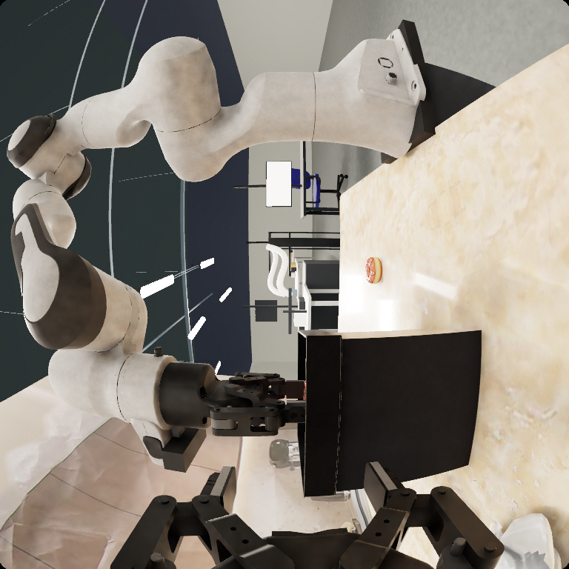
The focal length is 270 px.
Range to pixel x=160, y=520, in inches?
3.0 in
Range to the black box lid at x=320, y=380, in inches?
8.2 in
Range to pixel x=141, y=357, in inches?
10.7 in
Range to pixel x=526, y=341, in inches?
6.1 in
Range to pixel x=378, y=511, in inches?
3.2 in
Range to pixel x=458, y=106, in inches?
11.0 in
